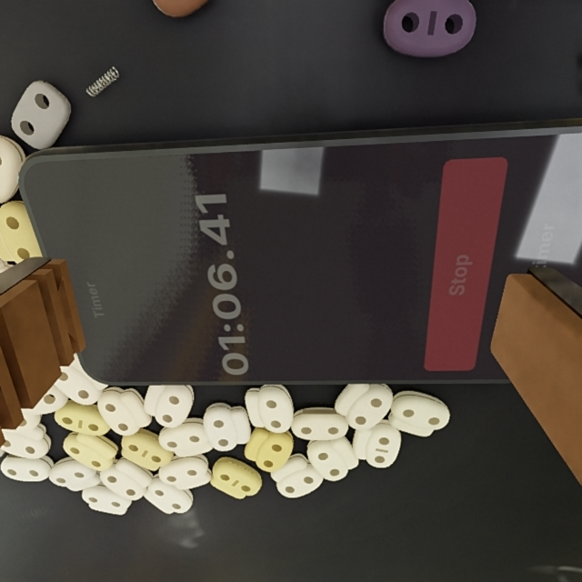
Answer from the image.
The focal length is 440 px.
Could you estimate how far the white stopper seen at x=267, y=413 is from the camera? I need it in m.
roughly 0.149 meters
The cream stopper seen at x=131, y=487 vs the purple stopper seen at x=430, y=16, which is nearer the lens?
the purple stopper
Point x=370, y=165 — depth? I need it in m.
roughly 0.106 meters
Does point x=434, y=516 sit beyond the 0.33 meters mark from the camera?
no
